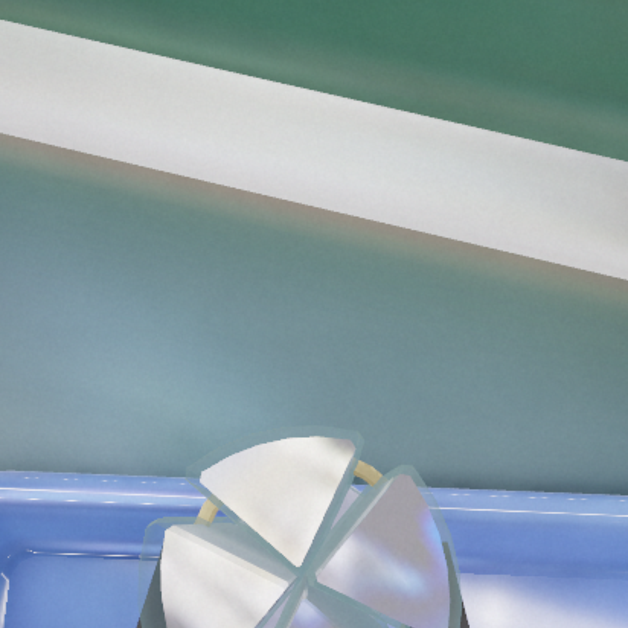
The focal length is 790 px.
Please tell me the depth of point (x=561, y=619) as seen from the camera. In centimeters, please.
22.0 centimeters
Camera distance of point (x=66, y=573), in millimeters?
226 millimeters
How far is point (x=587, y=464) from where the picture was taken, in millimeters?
235 millimeters
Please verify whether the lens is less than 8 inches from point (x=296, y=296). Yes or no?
no
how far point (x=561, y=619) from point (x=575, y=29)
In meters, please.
0.286 meters
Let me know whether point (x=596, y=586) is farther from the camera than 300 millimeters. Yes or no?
no
